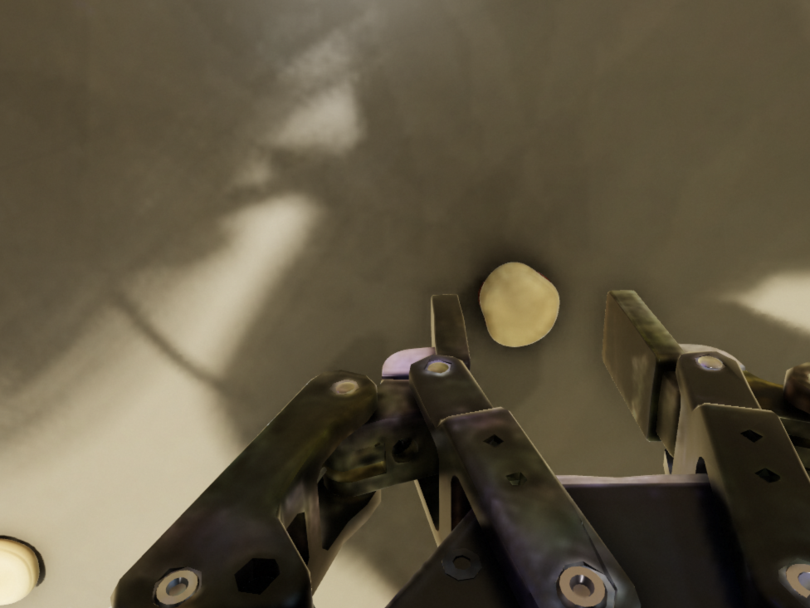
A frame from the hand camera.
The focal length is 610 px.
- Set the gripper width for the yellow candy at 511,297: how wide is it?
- Approx. 22 mm
